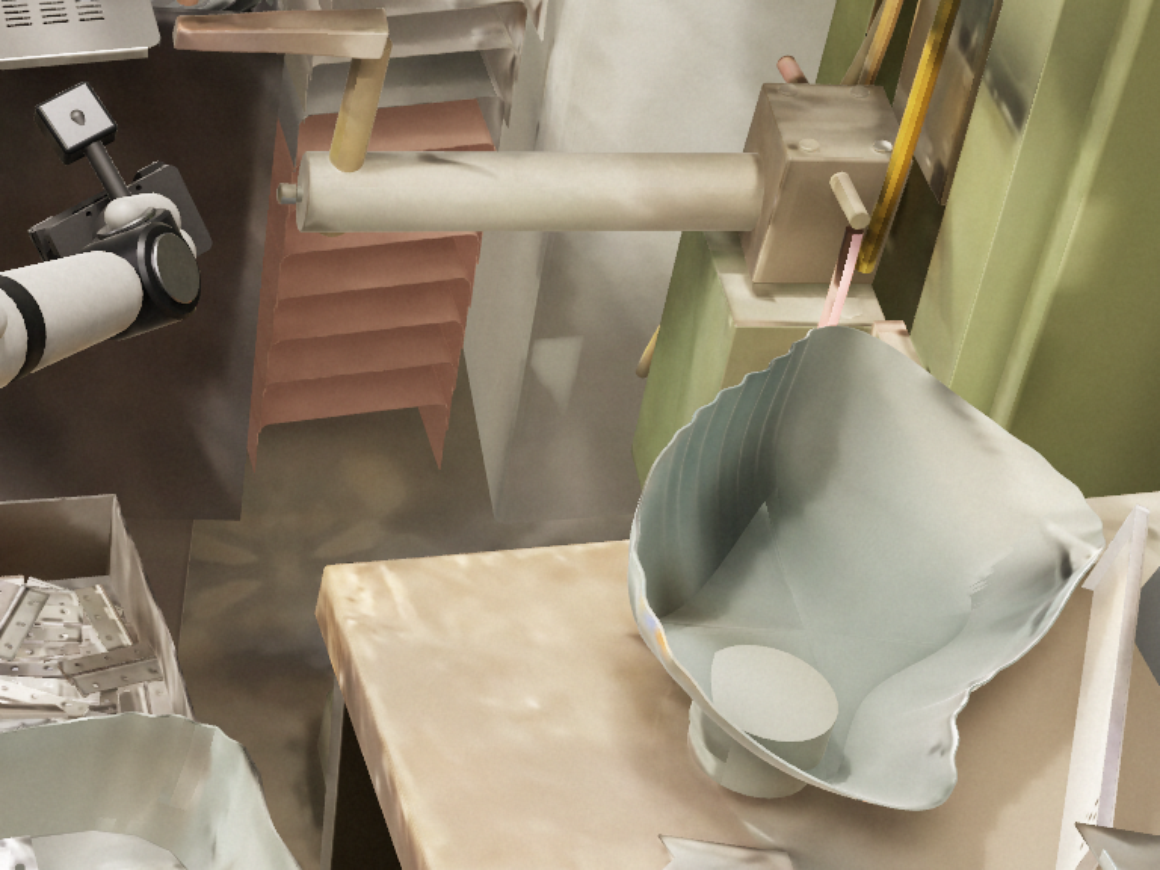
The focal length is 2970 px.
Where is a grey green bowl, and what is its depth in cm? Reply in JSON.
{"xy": [863, 624], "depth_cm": 201.8}
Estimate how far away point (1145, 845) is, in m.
1.774
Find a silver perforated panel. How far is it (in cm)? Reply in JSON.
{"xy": [17, 46], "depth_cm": 228.8}
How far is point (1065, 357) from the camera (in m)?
2.223
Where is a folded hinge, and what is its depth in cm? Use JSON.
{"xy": [112, 626], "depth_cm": 212.1}
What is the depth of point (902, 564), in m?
2.070
